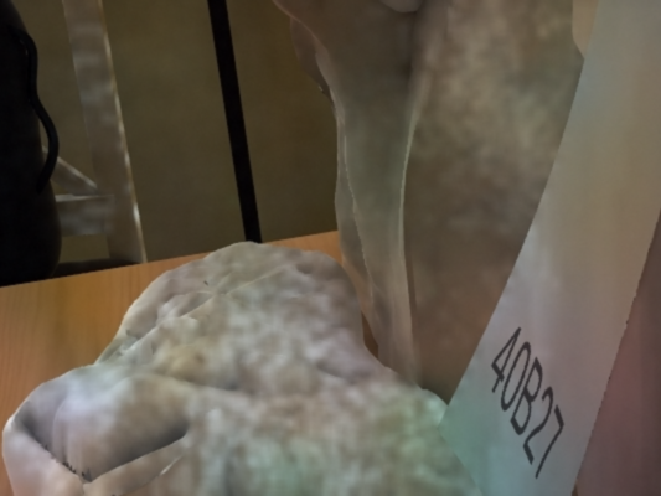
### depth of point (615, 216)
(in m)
about 0.243 m

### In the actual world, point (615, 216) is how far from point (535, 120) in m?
about 0.175 m

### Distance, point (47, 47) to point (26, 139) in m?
about 0.351 m

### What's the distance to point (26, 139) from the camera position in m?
about 1.039 m

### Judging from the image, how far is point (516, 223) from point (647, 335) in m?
about 0.137 m

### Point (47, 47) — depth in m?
about 1.353 m

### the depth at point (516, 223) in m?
about 0.418 m

